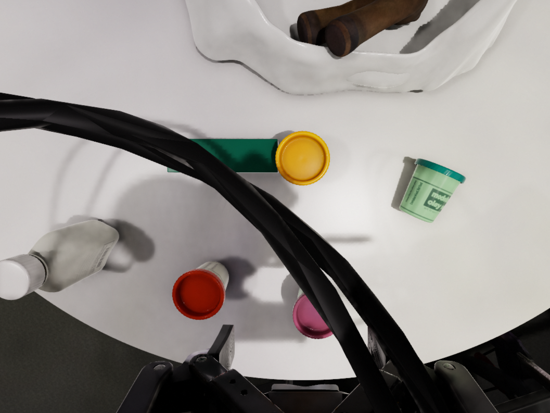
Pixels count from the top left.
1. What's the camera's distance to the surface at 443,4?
about 0.307 m
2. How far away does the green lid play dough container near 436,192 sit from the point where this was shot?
about 0.288 m
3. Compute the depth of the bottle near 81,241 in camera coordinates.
about 0.294 m
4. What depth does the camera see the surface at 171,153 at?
about 0.057 m
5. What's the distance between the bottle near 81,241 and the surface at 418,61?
about 0.352 m
